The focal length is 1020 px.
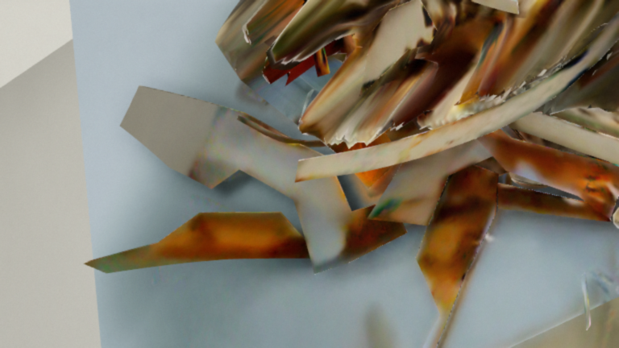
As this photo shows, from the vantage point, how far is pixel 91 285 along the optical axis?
159.8 centimetres

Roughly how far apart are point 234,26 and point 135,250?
0.368ft

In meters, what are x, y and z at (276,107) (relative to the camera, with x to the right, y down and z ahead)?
(-0.014, -0.029, 0.446)

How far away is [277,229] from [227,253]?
22mm

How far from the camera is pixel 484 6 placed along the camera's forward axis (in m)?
0.386

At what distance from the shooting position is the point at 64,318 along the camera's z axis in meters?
1.598

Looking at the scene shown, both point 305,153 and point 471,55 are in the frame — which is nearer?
point 471,55

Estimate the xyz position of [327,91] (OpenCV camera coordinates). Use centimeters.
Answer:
(0.7, -3.2, 40.2)

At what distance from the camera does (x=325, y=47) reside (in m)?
0.429

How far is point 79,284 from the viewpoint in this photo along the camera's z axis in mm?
1614

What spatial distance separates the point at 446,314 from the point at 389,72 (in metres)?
0.104

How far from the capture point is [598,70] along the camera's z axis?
0.344m

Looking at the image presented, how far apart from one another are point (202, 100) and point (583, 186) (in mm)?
199

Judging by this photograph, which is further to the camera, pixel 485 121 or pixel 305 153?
pixel 305 153

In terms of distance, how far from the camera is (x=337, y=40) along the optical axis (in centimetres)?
43.6

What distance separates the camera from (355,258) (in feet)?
1.292

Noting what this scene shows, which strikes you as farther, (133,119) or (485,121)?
(133,119)
